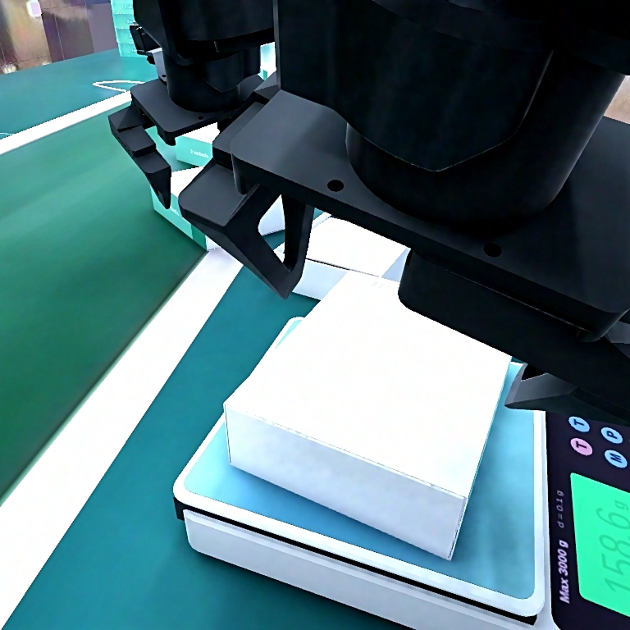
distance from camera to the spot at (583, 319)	4.5in
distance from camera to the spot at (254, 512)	8.2in
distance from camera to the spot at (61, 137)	31.8in
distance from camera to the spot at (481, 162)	4.1in
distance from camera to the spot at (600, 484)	9.5in
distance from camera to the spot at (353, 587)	8.0in
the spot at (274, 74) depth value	7.1in
